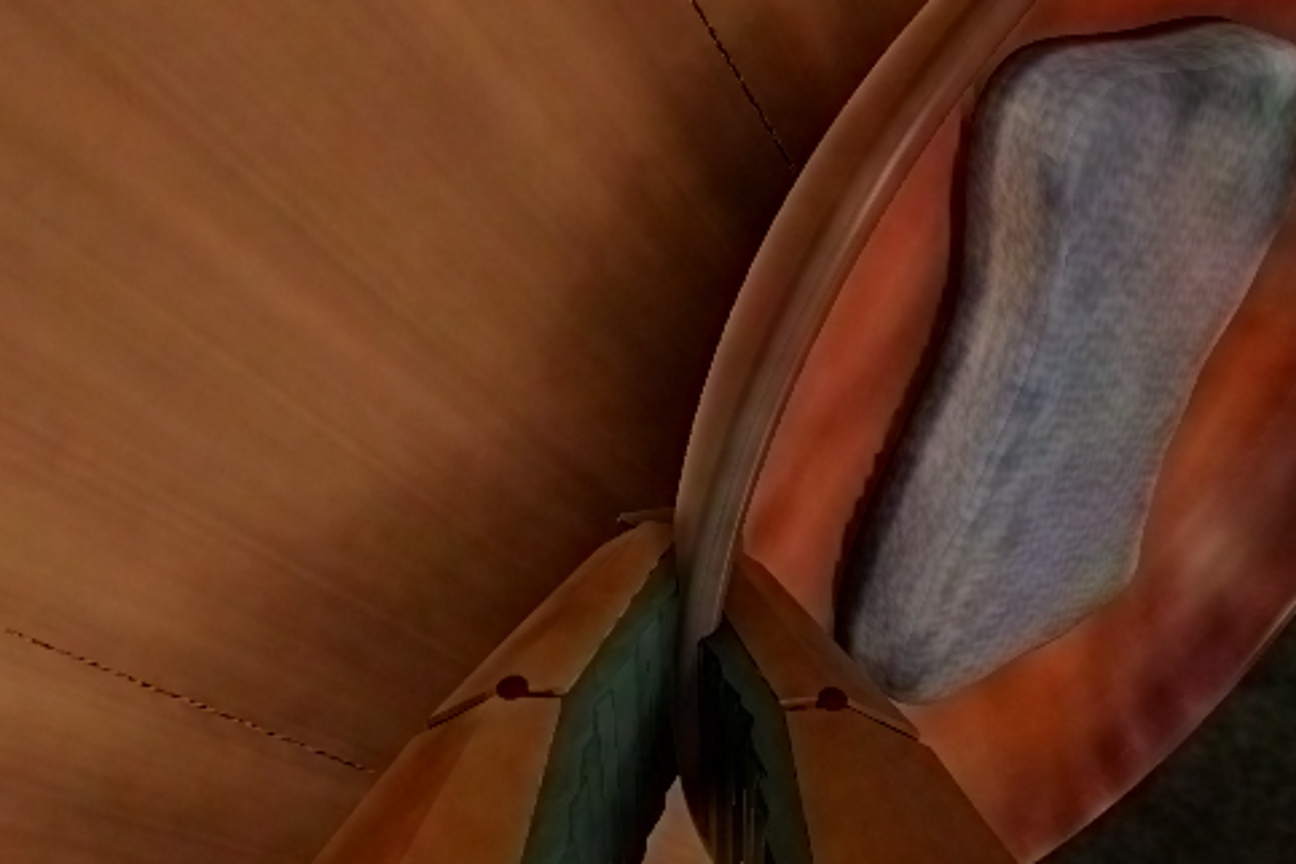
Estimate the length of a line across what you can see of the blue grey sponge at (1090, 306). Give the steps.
True span ~ 12.3 cm
Opposite edges: (987, 676), (1171, 19)
Apparent span = sqrt((1171 - 987)**2 + (676 - 19)**2) = 682 px
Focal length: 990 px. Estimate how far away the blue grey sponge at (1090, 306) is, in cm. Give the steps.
Distance from the camera = focal length * true span / apparent span = 990 * 12.3 / 682 = 17.9 cm
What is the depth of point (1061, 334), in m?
0.157
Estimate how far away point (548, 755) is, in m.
0.093
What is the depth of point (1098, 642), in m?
0.241
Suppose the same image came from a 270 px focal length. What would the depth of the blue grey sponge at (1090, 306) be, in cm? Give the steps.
Distance from the camera = focal length * true span / apparent span = 270 * 12.3 / 682 = 4.9 cm
